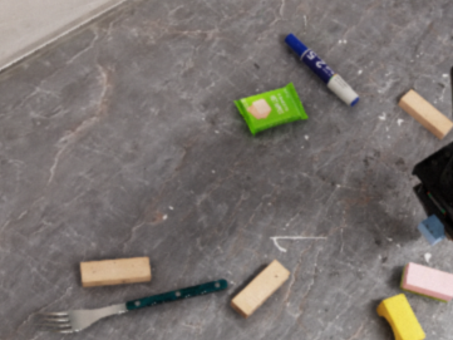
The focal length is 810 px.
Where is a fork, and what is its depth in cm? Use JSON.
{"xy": [87, 318], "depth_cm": 88.9}
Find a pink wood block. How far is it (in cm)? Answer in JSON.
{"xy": [432, 281], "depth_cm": 96.1}
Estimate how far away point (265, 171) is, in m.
1.014
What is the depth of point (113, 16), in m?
1.064
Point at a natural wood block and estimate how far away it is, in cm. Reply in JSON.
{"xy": [429, 116], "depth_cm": 108.3}
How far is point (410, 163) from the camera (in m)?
1.063
